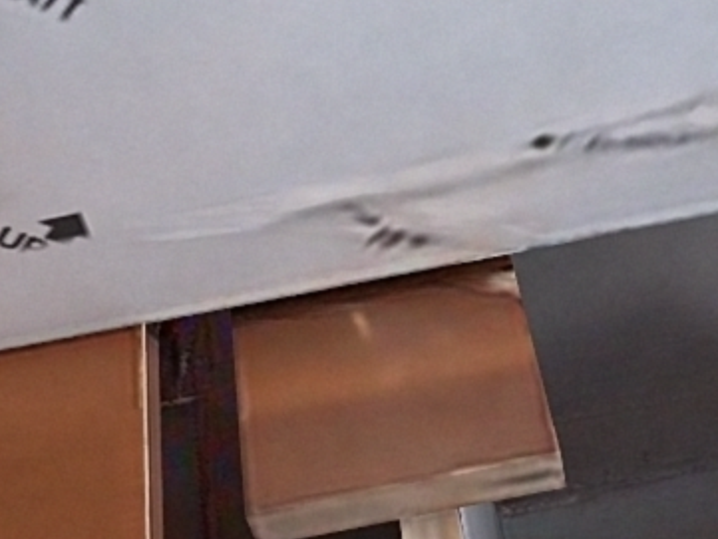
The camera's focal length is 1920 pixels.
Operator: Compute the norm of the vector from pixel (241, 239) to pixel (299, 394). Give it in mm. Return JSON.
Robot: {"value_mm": 50}
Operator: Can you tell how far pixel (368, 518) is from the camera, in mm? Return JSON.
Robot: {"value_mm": 549}
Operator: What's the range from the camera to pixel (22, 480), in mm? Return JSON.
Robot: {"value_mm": 544}
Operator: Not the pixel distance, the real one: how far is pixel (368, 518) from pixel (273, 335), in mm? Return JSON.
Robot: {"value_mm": 67}
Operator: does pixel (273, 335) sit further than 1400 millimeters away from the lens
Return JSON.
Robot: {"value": false}
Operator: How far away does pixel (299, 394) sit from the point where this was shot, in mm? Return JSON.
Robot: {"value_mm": 564}
